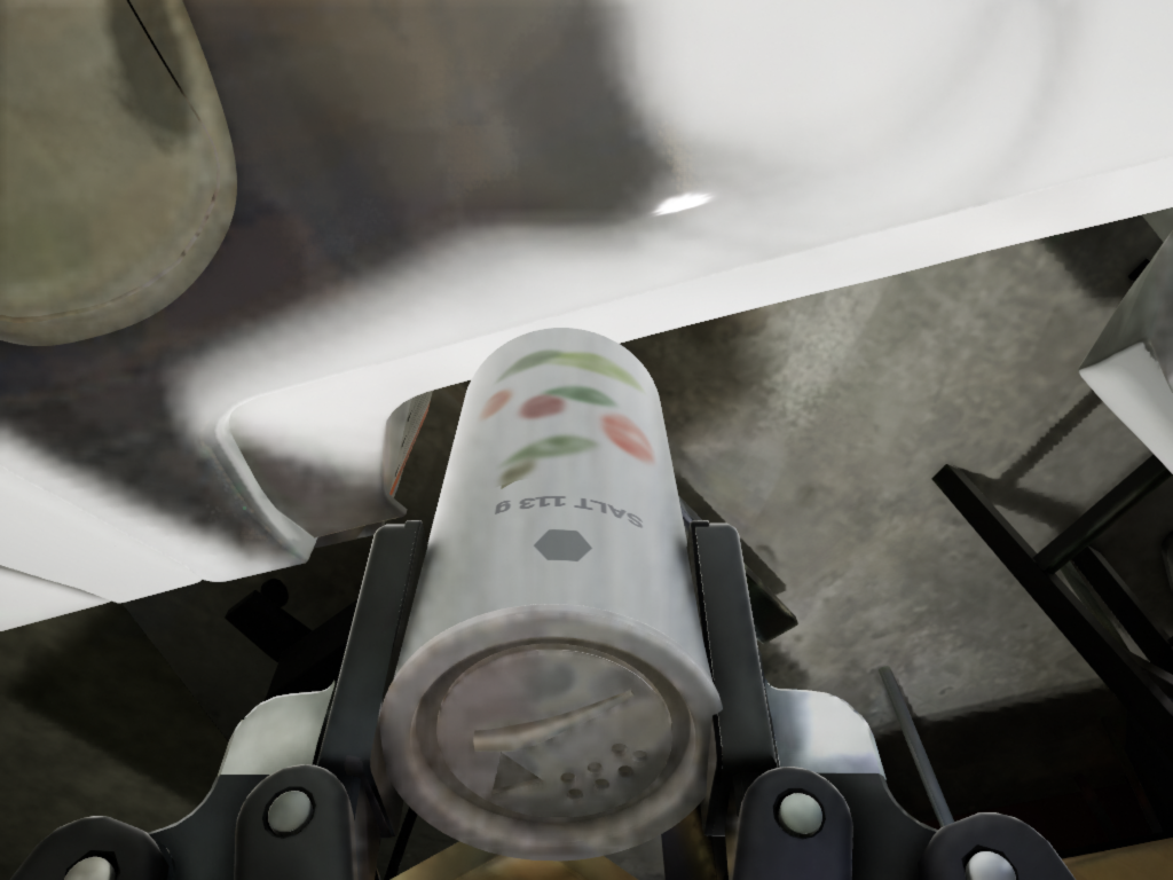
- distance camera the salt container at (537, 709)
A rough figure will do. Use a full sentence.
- The range from the camera to the salt container at (537, 709) is 11 cm.
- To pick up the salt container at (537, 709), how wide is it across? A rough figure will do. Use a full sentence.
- A grasp on the salt container at (537, 709) requires a jaw opening of about 4 cm.
